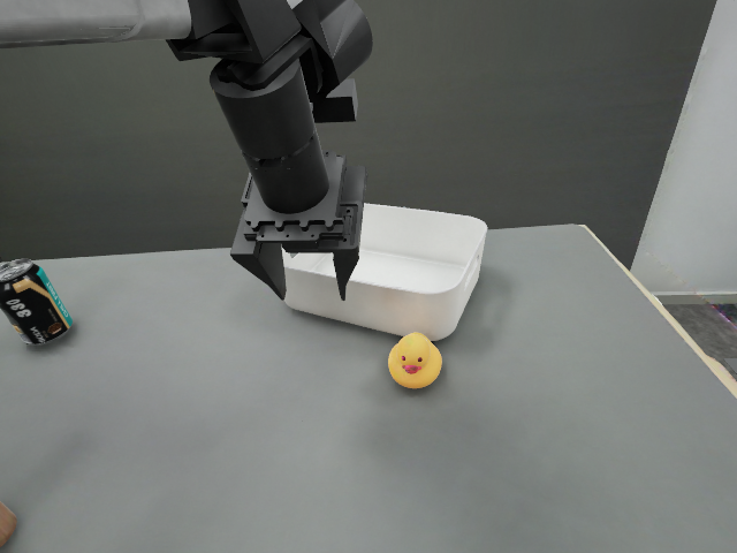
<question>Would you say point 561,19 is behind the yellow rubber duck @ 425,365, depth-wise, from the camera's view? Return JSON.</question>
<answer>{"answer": true}</answer>
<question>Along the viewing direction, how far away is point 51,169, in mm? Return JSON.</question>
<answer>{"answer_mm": 1496}</answer>
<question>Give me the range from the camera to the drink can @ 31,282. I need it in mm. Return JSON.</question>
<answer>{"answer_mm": 576}</answer>
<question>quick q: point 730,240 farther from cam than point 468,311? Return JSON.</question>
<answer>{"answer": true}</answer>
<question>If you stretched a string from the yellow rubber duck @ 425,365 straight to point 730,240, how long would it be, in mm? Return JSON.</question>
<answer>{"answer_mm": 1685}</answer>
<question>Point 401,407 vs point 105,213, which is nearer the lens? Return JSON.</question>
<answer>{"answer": "point 401,407"}</answer>
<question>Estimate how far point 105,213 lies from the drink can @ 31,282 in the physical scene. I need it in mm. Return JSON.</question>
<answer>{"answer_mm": 1159}</answer>
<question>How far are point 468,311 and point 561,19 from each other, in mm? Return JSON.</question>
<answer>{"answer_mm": 978}</answer>
